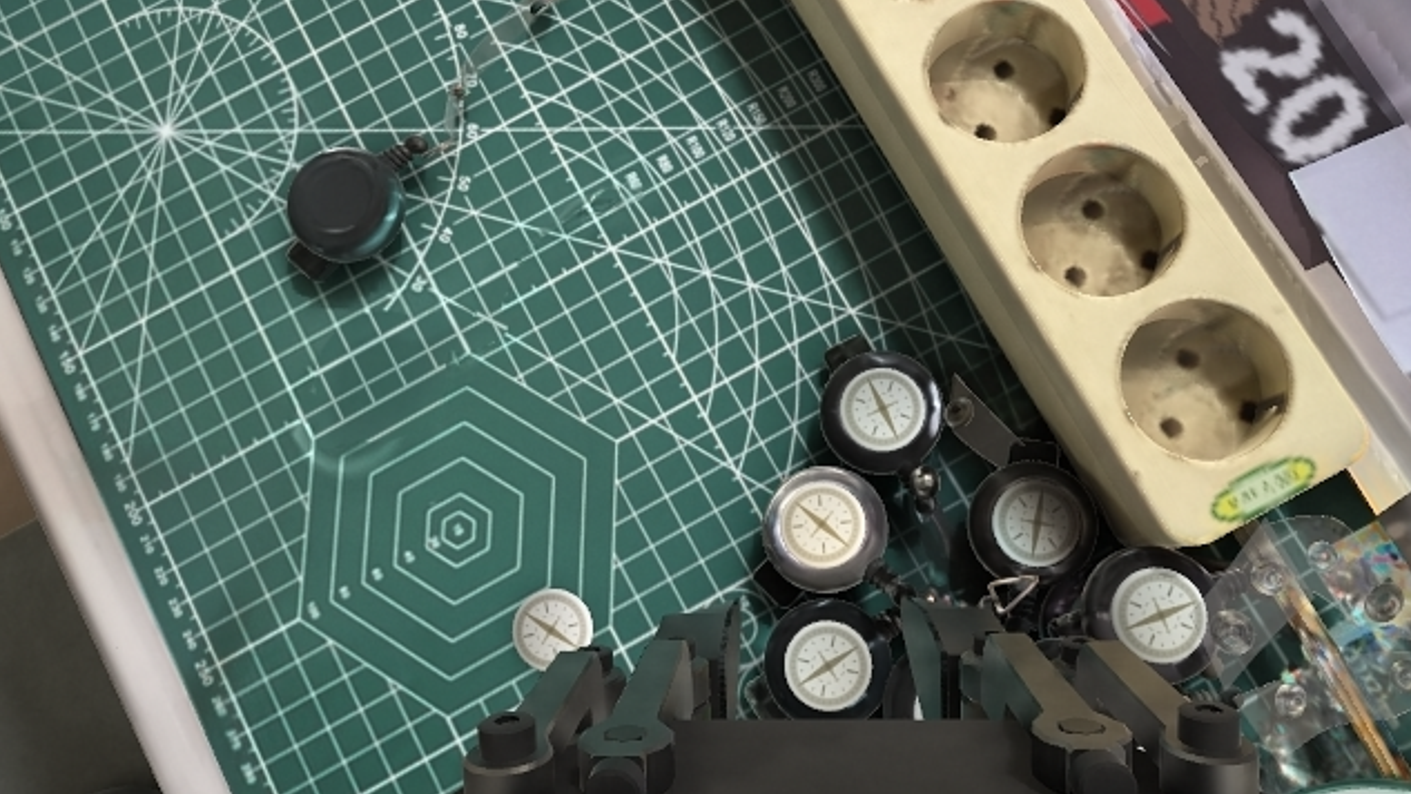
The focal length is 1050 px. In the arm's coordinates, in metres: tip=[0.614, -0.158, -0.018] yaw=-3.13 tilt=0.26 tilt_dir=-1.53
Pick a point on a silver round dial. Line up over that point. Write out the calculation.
Silver round dial: at (823, 516)
Where the gripper would land: (818, 609)
Offset right in the picture ~ 0.002 m
Offset up in the picture ~ 0.023 m
Picture right, in the arm's axes = (cos(yaw), sin(yaw)) = (cos(-3.13), sin(-3.13)) = (-1.000, -0.012)
Picture up, in the arm's axes = (-sin(yaw), cos(yaw)) = (0.012, -1.000)
Move = offset right * picture right + offset up * picture up = 0.002 * (-1.000, -0.012) + 0.023 * (0.012, -1.000) = (-0.002, -0.023) m
New position = tip + move = (0.614, -0.158) + (-0.002, -0.023) = (0.612, -0.181) m
Distance to move = sqrt((-0.002)**2 + (-0.023)**2) = 0.023 m
Lined up already (within 0.02 m)? 0.023 >= 0.02, so no
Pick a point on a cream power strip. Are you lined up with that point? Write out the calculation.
Cream power strip: at (1162, 313)
Where the gripper would land: (818, 609)
Offset right in the picture ~ 0.087 m
Offset up in the picture ~ 0.069 m
Picture right, in the arm's axes = (cos(yaw), sin(yaw)) = (cos(-3.13), sin(-3.13)) = (-1.000, -0.012)
Picture up, in the arm's axes = (-sin(yaw), cos(yaw)) = (0.012, -1.000)
Move = offset right * picture right + offset up * picture up = 0.087 * (-1.000, -0.012) + 0.069 * (0.012, -1.000) = (-0.086, -0.070) m
New position = tip + move = (0.614, -0.158) + (-0.086, -0.070) = (0.528, -0.228) m
Distance to move = sqrt((-0.086)**2 + (-0.070)**2) = 0.111 m
Lined up (within 0.02 m)? 0.111 >= 0.02, so no
